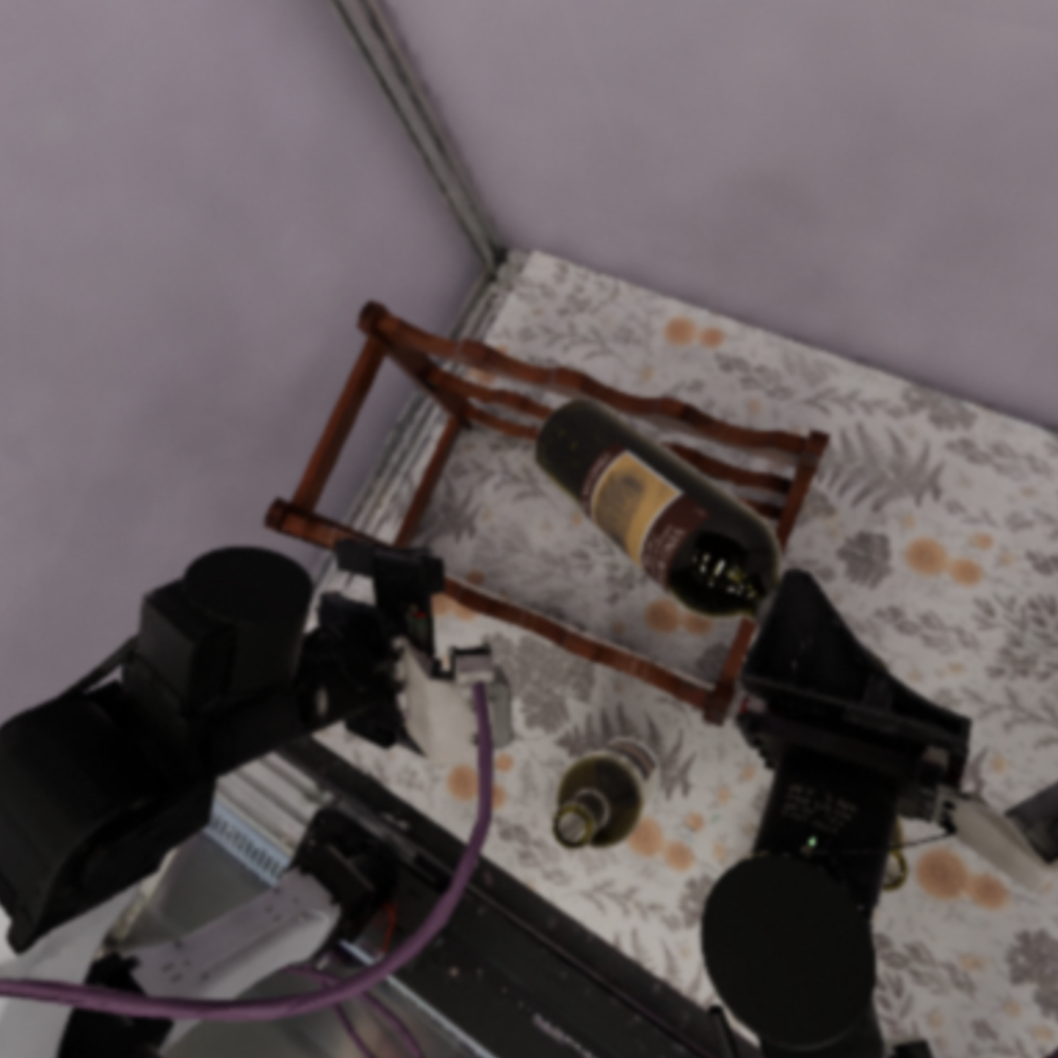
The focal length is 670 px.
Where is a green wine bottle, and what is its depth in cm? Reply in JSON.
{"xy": [645, 479], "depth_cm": 43.8}
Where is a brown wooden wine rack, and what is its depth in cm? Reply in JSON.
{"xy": [379, 335], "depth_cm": 64.6}
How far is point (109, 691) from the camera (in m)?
0.330
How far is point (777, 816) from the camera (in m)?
0.314
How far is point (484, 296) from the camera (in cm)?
96.1
